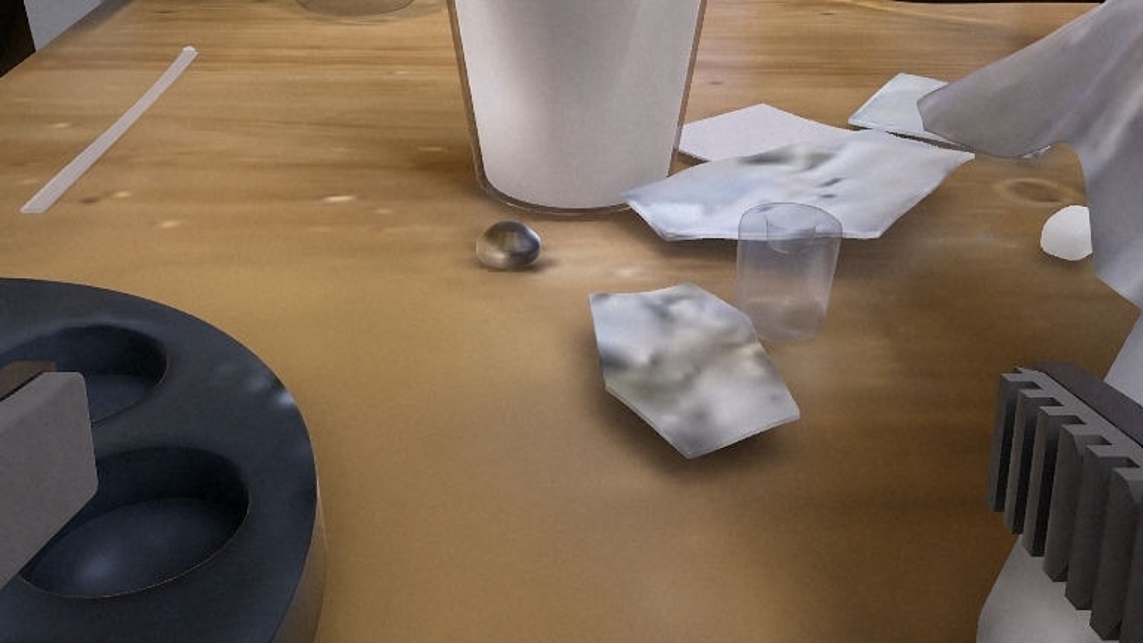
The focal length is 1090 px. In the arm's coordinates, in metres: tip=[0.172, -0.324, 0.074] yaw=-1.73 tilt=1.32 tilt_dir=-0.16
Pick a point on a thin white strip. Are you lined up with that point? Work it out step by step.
Thin white strip: pixel (46, 198)
Going straight down, the gripper lands: below the image
Error right in the image: about -0.153 m
Error up in the image: about 0.217 m
Image right, in the arm's axes = (cos(yaw), sin(yaw)) = (cos(-1.73), sin(-1.73)) = (-0.159, -0.987)
Image up, in the arm's axes = (-sin(yaw), cos(yaw)) = (0.987, -0.159)
Move = error right * image right + error up * image up = -0.153 * (-0.159, -0.987) + 0.217 * (0.987, -0.159) = (0.239, 0.117) m
New position = tip + move = (0.172, -0.324) + (0.239, 0.117) = (0.411, -0.207) m
Length of the move = sqrt(0.239^2 + 0.117^2) = 0.266 m
Lined up (within 0.02 m)? 0.266 >= 0.02, so no
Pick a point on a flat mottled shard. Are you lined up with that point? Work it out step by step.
Flat mottled shard: pixel (704, 356)
Going straight down, the gripper lands: below the image
Error right in the image: about 0.030 m
Error up in the image: about 0.119 m
Image right, in the arm's axes = (cos(yaw), sin(yaw)) = (cos(-1.73), sin(-1.73)) = (-0.159, -0.987)
Image up, in the arm's axes = (-sin(yaw), cos(yaw)) = (0.987, -0.159)
Move = error right * image right + error up * image up = 0.030 * (-0.159, -0.987) + 0.119 * (0.987, -0.159) = (0.113, -0.049) m
New position = tip + move = (0.172, -0.324) + (0.113, -0.049) = (0.285, -0.373) m
Length of the move = sqrt(0.113^2 + (-0.049)^2) = 0.123 m
Lined up (within 0.02 m)? 0.123 >= 0.02, so no
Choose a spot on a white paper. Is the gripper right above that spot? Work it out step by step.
White paper: pixel (886, 171)
Going straight down, the gripper lands: below the image
Error right in the image: about 0.092 m
Error up in the image: about 0.214 m
Image right, in the arm's axes = (cos(yaw), sin(yaw)) = (cos(-1.73), sin(-1.73)) = (-0.159, -0.987)
Image up, in the arm's axes = (-sin(yaw), cos(yaw)) = (0.987, -0.159)
Move = error right * image right + error up * image up = 0.092 * (-0.159, -0.987) + 0.214 * (0.987, -0.159) = (0.197, -0.125) m
New position = tip + move = (0.172, -0.324) + (0.197, -0.125) = (0.369, -0.449) m
Length of the move = sqrt(0.197^2 + (-0.125)^2) = 0.233 m
Lined up (within 0.02 m)? 0.233 >= 0.02, so no
